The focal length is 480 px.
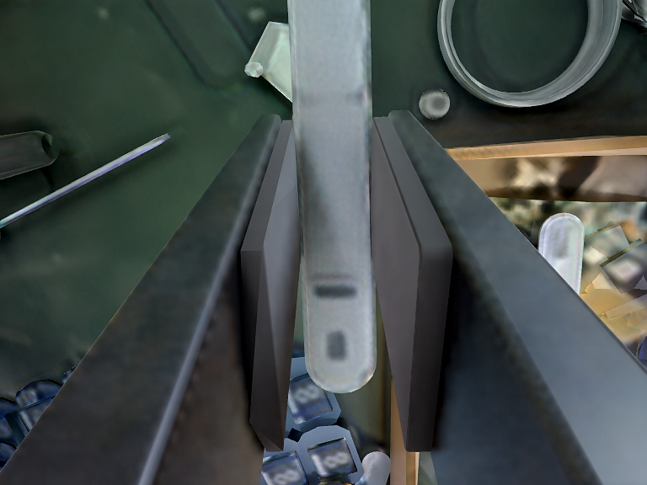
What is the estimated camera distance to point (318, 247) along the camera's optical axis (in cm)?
9.9

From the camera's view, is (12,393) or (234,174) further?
(12,393)

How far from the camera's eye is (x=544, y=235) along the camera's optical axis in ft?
0.504

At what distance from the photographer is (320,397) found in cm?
18.7

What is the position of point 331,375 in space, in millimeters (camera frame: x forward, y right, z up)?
(104, 2, -29)

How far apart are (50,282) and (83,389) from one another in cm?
18.4

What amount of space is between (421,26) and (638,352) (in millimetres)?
141

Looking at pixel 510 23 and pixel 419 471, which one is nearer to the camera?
pixel 510 23

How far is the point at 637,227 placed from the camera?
6.59 inches

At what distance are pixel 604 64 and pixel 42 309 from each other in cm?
23.0

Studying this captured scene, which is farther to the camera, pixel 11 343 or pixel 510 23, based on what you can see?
pixel 11 343

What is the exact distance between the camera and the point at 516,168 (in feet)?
0.566

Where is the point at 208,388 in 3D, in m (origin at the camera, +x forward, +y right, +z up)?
(0.033, -0.008, -0.010)

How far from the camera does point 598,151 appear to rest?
0.131 meters

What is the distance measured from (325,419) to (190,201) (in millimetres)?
102

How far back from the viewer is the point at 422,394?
52mm

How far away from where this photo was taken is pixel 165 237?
183mm
